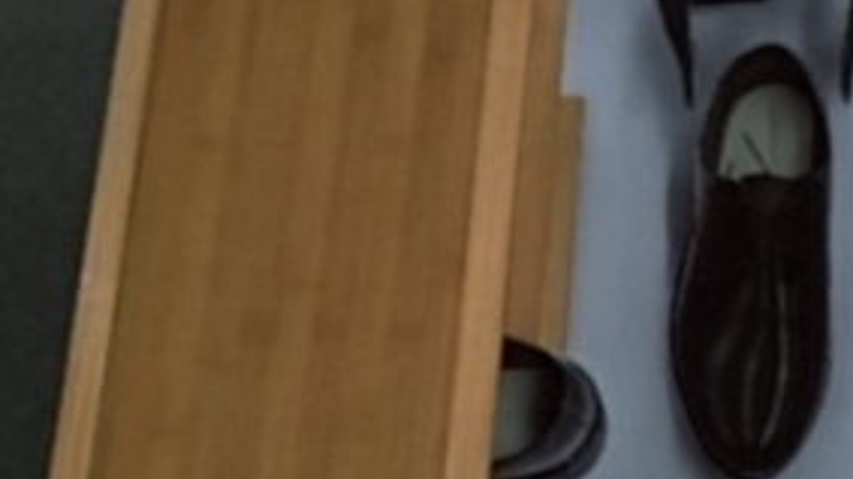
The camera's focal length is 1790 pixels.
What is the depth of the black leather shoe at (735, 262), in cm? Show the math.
True size: about 9.7 cm
Edges: (681, 262), (831, 264)
Size in the image = sqrt((831 - 681)^2 + (264 - 262)^2) = 150 px
Depth = focal length * true size / size in the image = 1790 * 9.7 / 150 = 115.8 cm
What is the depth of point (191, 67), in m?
0.972
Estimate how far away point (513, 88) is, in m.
0.916
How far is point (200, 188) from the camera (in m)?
0.951
